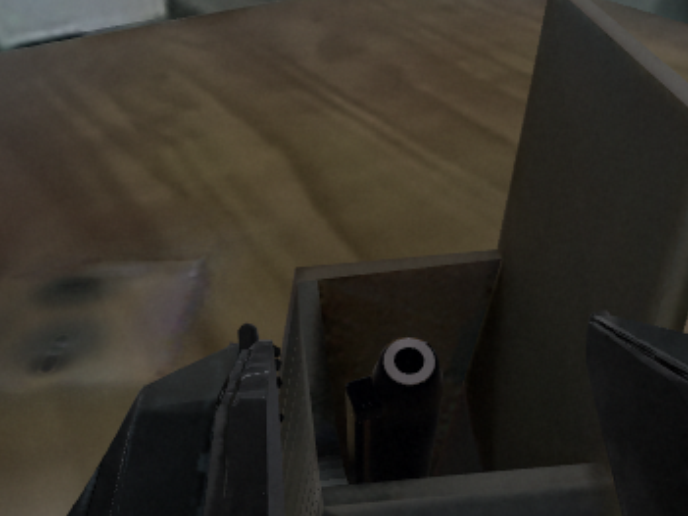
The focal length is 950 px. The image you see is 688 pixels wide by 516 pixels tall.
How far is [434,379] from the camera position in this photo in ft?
0.43

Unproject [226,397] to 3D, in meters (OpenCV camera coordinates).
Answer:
(-0.010, 0.012, 0.079)

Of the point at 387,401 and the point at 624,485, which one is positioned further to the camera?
the point at 387,401

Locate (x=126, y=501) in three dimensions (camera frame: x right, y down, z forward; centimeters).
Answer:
(-1.5, 1.7, 6.4)

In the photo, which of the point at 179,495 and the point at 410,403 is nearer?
the point at 179,495

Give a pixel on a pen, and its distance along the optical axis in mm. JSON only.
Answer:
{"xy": [394, 412], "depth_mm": 134}

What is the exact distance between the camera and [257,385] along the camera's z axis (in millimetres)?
82

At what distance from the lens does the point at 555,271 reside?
0.599ft

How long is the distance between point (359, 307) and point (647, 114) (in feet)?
0.31

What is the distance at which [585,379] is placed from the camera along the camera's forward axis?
16.5 cm

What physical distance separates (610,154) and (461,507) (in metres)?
0.06

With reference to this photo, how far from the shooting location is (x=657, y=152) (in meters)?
0.14

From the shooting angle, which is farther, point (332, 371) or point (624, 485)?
point (332, 371)

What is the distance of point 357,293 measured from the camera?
0.22 meters

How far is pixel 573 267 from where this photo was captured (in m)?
0.17

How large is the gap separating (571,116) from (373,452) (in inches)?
2.87

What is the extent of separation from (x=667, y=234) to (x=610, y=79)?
0.04 metres

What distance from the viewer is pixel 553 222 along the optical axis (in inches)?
7.28
